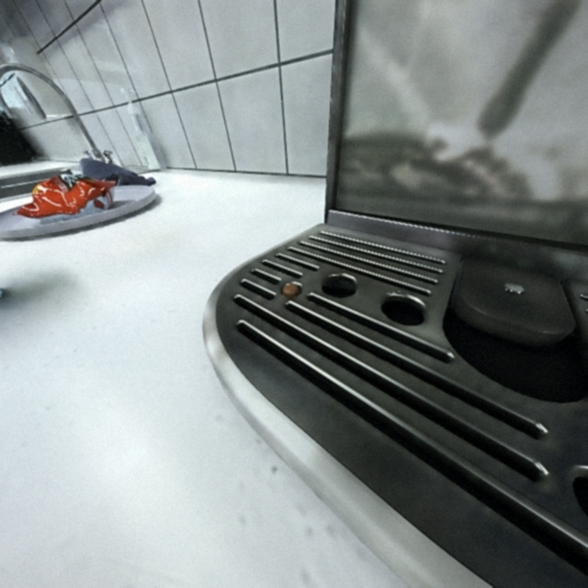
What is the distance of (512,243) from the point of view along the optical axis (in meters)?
0.105

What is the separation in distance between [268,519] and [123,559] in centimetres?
5.1

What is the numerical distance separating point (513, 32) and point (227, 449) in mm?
222

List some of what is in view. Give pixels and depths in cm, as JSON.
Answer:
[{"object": "tap spout", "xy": [5, 68], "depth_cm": 71.6}, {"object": "grey plate", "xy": [130, 194], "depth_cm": 48.1}, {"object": "red chip bag", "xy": [67, 198], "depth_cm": 35.1}, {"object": "drip tray grid", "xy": [495, 543], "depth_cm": 3.9}, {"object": "clear pump bottle", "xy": [156, 160], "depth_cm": 75.4}]

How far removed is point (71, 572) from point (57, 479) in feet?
0.119

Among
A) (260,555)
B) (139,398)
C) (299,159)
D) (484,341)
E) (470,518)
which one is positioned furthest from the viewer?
(299,159)

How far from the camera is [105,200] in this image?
15.05 inches

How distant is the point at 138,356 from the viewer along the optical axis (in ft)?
0.437

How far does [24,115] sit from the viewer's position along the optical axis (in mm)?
1346

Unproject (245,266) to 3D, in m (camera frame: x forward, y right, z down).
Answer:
(0.123, -0.030, -0.017)

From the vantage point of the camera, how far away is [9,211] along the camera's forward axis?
385mm

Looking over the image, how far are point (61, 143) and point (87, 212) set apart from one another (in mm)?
1653

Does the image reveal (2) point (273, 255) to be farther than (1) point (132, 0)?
No

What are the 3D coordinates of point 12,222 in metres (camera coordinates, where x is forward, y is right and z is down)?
(0.365, -0.514, -0.130)

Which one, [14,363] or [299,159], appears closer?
[14,363]

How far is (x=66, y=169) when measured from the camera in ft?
3.534

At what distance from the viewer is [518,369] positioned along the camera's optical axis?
0.078m

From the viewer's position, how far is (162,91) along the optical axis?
618 millimetres
